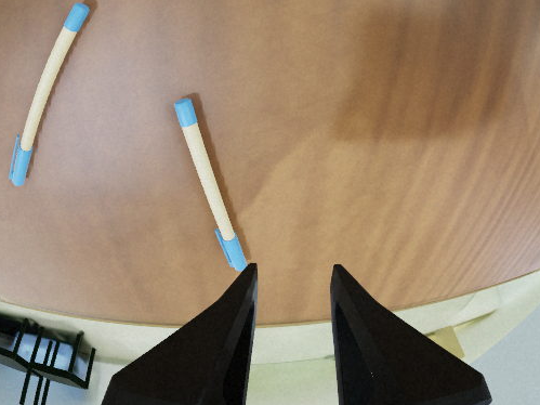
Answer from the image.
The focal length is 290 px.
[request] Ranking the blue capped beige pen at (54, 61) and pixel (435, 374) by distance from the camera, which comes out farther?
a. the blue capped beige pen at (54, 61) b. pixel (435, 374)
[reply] a. the blue capped beige pen at (54, 61)
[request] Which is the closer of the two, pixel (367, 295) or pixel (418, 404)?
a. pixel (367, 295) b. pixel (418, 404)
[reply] b. pixel (418, 404)
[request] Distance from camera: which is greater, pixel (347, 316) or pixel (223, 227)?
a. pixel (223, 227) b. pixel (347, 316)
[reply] a. pixel (223, 227)
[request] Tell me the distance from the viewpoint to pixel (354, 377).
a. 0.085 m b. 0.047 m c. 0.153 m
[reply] a. 0.085 m
